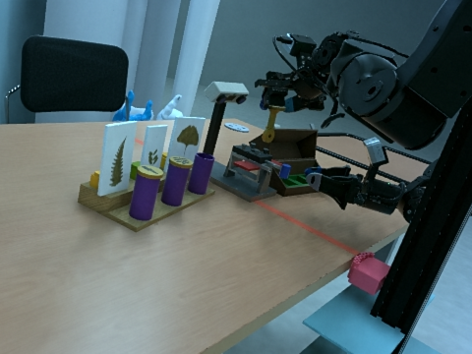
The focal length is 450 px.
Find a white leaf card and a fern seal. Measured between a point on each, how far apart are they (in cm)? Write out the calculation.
White leaf card: at (118, 148), depth ~ 66.6 cm
Fern seal: at (149, 172), depth ~ 65.9 cm
Gap across the image ~ 5.8 cm
Depth gap = 66.6 - 65.9 = 0.7 cm
Distance = sqrt(gap across the image**2 + depth gap**2) = sqrt(5.8**2 + 0.7**2) = 5.8 cm
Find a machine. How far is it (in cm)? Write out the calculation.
Pixel: (244, 187)
Edge pixels: (236, 196), (260, 151)
Apparent span = sqrt((260 - 236)**2 + (196 - 151)**2) = 51 px
Real span ~ 10.3 cm
Distance = focal length * real span / apparent span = 450 * 10.3 / 51 = 90.9 cm
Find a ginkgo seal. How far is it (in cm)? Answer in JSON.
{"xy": [266, 132], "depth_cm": 86.8}
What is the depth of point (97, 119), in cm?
231.7
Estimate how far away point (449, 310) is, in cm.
220.5
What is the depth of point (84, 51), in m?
1.64
